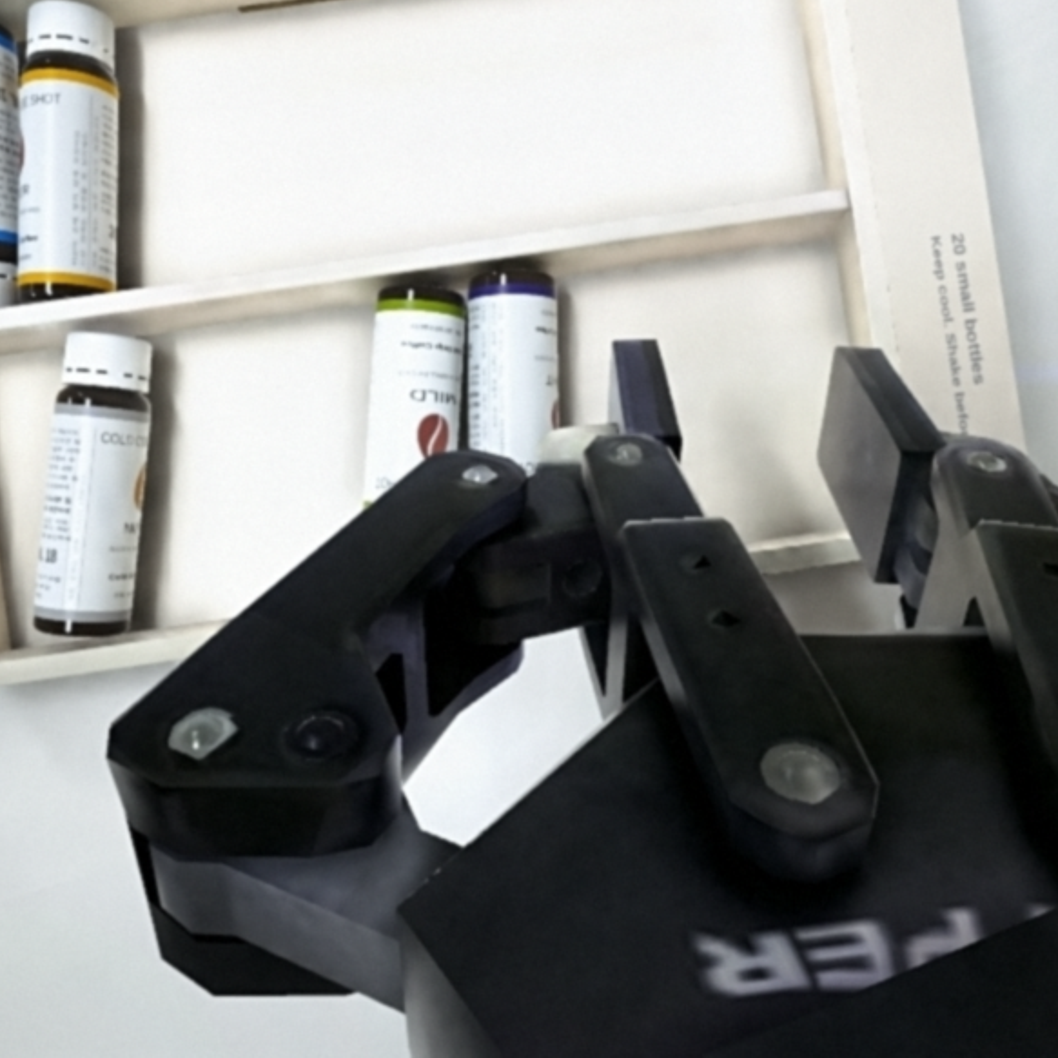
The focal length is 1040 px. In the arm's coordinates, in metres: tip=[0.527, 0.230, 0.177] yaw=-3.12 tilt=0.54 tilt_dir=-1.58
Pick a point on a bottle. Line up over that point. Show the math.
Bottle: pixel (84, 126)
Where the gripper would land: (651, 437)
Error right in the image ~ -0.151 m
Error up in the image ~ 0.077 m
Image right, in the arm's axes = (cos(yaw), sin(yaw)) = (cos(-3.12), sin(-3.12)) = (-1.000, -0.022)
Image up, in the arm's axes = (-sin(yaw), cos(yaw)) = (0.022, -1.000)
Move = error right * image right + error up * image up = -0.151 * (-1.000, -0.022) + 0.077 * (0.022, -1.000) = (0.153, -0.074) m
New position = tip + move = (0.527, 0.230) + (0.153, -0.074) = (0.680, 0.156) m
Length of the move = sqrt(0.153**2 + (-0.074)**2) = 0.170 m
Lined up already (within 0.02 m)? 0.170 >= 0.02, so no
